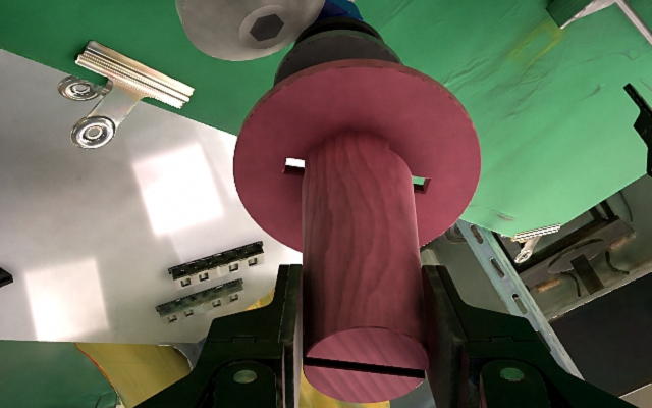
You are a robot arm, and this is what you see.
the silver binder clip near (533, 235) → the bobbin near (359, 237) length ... 76.9 centimeters.
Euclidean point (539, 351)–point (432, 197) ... 8.2 centimeters.
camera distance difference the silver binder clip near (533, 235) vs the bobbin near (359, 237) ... 72.4 centimeters.
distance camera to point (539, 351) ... 12.2 centimeters.
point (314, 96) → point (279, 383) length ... 8.1 centimeters.
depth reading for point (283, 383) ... 12.5 centimeters.
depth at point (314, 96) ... 17.7 centimeters.
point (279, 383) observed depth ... 12.2 centimeters.
